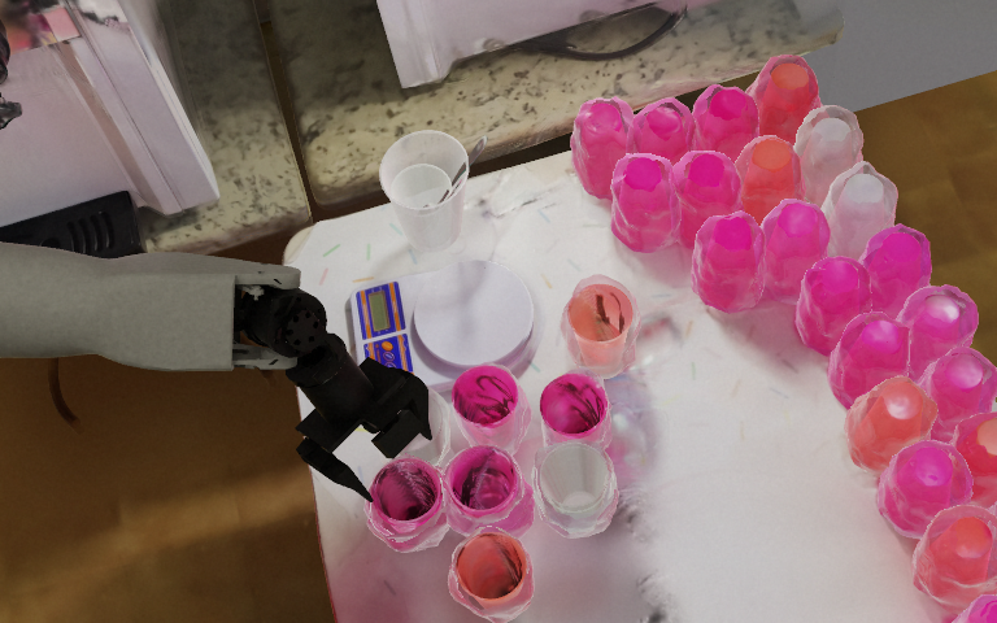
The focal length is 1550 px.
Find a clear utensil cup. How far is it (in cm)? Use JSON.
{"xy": [405, 182], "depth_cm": 188.2}
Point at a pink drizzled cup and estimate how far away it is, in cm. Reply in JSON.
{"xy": [479, 475], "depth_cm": 171.8}
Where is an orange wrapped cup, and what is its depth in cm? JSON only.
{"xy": [608, 309], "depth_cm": 179.3}
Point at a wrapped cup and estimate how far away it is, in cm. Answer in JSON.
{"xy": [927, 486], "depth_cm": 161.5}
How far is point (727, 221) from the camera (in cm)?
177.7
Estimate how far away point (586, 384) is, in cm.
172.2
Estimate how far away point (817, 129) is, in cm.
182.1
